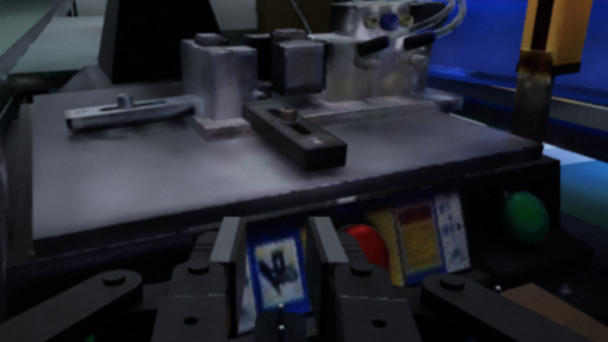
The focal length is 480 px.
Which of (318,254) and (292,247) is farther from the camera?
(292,247)

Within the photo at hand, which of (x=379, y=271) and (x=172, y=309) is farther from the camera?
(x=379, y=271)

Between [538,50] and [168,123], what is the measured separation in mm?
297

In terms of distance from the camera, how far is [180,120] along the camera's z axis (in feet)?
1.39

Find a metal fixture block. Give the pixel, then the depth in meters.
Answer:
(209,70), 0.376 meters

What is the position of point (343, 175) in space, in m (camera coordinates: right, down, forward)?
(0.024, 0.004, 0.314)

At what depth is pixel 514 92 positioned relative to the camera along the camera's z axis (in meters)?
0.56

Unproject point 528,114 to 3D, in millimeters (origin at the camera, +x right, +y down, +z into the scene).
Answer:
(174, -42, 407)

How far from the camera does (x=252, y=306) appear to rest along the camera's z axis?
26.9 centimetres

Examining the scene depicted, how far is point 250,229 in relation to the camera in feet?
0.89

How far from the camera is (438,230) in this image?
331 mm

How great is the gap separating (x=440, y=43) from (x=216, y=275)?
1.867 ft

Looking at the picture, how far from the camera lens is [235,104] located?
0.39 meters

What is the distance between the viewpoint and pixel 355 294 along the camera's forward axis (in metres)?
0.10

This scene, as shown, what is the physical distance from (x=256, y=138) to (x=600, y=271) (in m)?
0.28

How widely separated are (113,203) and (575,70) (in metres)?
0.35

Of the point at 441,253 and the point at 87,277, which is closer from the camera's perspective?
the point at 87,277

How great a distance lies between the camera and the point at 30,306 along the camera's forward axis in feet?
0.73

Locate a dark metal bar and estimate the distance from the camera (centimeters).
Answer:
[330, 153], 30.8 centimeters
